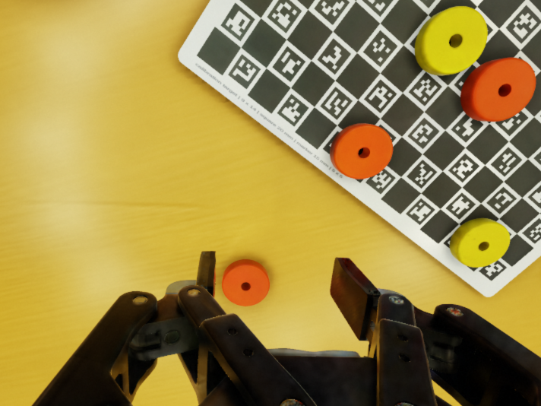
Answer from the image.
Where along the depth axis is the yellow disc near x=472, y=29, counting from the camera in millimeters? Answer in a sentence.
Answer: Looking through the camera, the yellow disc near x=472, y=29 is about 202mm away.
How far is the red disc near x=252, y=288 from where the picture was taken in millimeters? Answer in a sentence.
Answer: The distance from the camera to the red disc near x=252, y=288 is 245mm.
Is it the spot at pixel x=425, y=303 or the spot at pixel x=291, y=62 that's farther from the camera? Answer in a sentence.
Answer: Comparing how far the spot at pixel x=425, y=303 and the spot at pixel x=291, y=62 are from the camera, the farther is the spot at pixel x=425, y=303.
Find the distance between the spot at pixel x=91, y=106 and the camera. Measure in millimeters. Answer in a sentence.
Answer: The z-distance from the camera to the spot at pixel x=91, y=106 is 202mm.
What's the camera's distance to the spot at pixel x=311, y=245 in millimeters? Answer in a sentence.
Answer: The camera sees the spot at pixel x=311, y=245 at a depth of 253mm.
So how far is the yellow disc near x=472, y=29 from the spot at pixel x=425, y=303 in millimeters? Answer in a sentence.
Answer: Between the yellow disc near x=472, y=29 and the spot at pixel x=425, y=303, the distance is 200mm.
